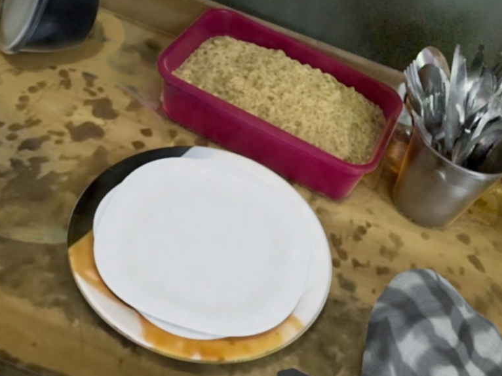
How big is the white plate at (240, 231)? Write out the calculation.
Physical size ≈ 20.8 cm
Opposite edges: (103, 213), (305, 280)
Size in the image = sqrt((305 - 103)^2 + (280 - 213)^2) = 213 px
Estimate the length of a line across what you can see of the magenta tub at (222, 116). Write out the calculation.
Physical size ≈ 28.5 cm
Opposite edges: (167, 46), (382, 154)
Size in the image = sqrt((382 - 167)^2 + (154 - 46)^2) = 241 px
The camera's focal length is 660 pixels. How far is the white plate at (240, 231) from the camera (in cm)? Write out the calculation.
Distance = focal length * physical size / size in the image = 660 * 20.8 / 213 = 64.5 cm
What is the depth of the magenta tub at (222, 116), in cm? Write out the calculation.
Distance = focal length * physical size / size in the image = 660 * 28.5 / 241 = 78.0 cm
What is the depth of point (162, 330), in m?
0.583
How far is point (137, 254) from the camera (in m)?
0.634
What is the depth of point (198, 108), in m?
0.768
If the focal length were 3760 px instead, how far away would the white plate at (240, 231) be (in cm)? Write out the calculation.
Distance = focal length * physical size / size in the image = 3760 * 20.8 / 213 = 367.2 cm
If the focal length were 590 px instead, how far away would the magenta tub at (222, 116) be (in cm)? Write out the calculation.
Distance = focal length * physical size / size in the image = 590 * 28.5 / 241 = 69.8 cm
